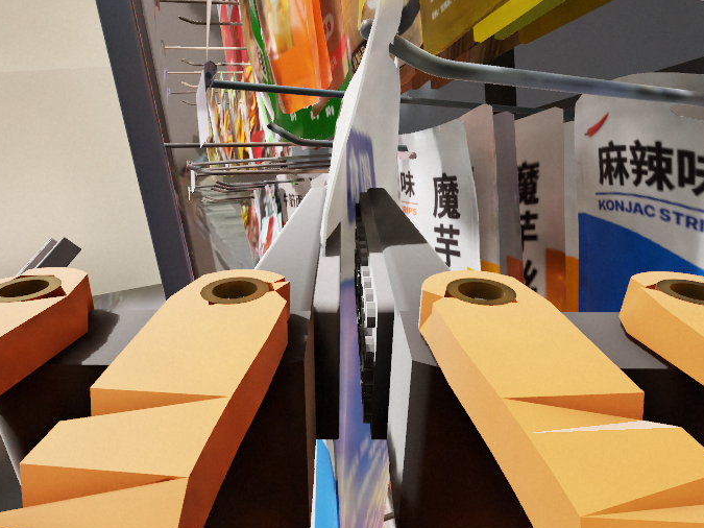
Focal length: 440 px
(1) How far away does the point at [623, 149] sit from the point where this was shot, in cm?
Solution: Approx. 23cm
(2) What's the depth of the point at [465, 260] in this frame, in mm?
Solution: Approx. 324mm
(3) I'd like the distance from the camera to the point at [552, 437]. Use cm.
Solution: Approx. 2cm
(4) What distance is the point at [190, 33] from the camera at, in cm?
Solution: Approx. 151cm
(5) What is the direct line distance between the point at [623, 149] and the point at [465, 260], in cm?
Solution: Approx. 12cm
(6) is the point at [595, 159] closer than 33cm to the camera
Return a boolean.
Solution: True
